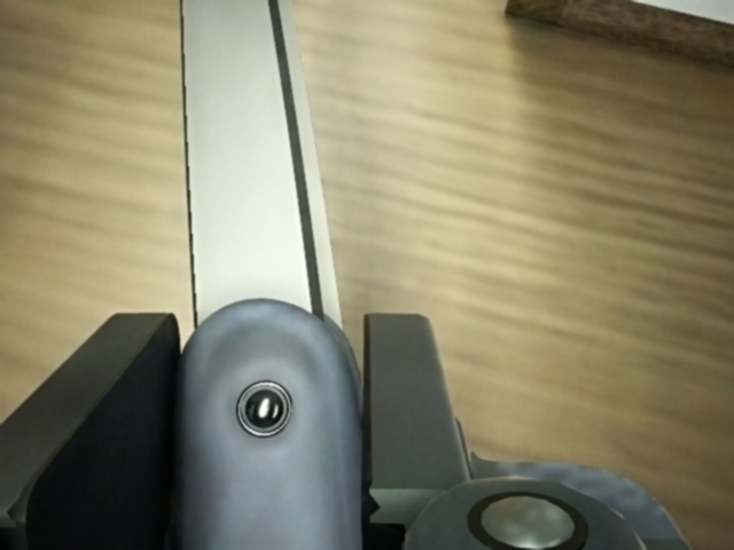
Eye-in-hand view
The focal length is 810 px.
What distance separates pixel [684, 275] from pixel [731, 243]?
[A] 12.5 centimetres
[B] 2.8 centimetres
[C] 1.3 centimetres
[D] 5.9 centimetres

C

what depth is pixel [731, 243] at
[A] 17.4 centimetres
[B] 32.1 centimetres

A

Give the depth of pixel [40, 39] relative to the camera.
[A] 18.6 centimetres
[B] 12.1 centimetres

A

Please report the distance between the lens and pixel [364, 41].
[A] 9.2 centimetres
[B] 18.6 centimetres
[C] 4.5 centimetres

B

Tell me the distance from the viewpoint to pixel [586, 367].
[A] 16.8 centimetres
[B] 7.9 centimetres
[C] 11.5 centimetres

A

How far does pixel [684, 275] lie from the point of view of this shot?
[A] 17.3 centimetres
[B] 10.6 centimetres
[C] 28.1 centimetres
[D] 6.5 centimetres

A

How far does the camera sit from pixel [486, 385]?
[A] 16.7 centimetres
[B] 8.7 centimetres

A

